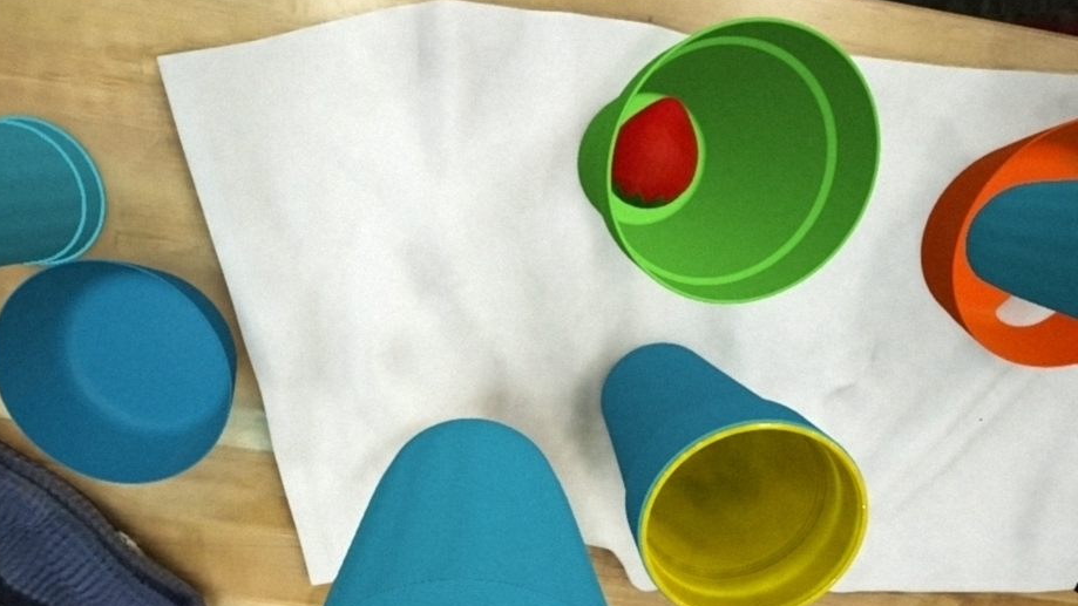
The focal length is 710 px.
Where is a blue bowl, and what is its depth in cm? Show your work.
Position in the image: (87, 349)
Endpoints: (90, 477), (133, 263)
Size in the image = √((133 - 90)² + (477 - 263)²) = 218 px
True size ≈ 11.6 cm
Distance = focal length × true size / size in the image = 710 × 11.6 / 218 = 37.8 cm
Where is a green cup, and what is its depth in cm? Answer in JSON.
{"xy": [799, 140], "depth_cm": 27.2}
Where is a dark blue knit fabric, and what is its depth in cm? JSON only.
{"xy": [80, 570], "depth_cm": 40.4}
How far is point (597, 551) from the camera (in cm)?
45.1
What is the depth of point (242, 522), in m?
0.442
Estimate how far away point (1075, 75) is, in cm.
35.6
